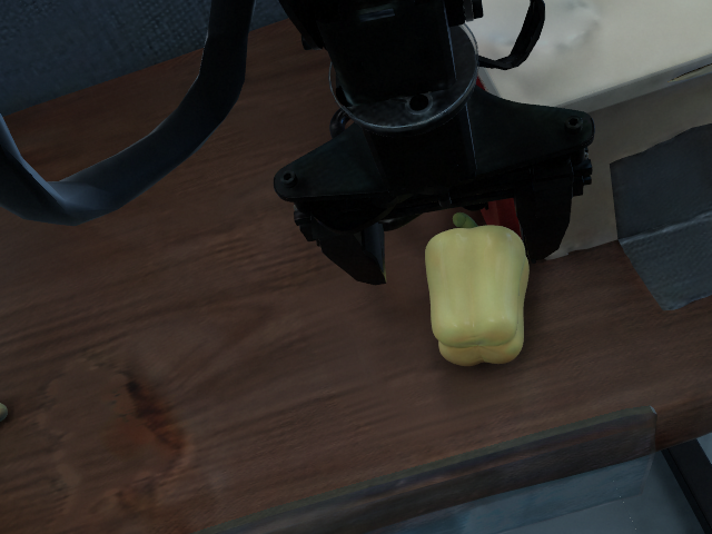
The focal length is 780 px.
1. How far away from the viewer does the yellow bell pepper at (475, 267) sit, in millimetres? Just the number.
336
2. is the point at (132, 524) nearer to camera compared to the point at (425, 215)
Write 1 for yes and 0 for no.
1
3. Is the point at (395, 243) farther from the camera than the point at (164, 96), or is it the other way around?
point at (164, 96)
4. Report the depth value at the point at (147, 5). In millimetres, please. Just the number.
562
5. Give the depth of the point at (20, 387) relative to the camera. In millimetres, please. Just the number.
413
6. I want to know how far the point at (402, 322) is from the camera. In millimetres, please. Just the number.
378
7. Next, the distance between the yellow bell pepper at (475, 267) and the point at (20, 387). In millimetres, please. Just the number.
251
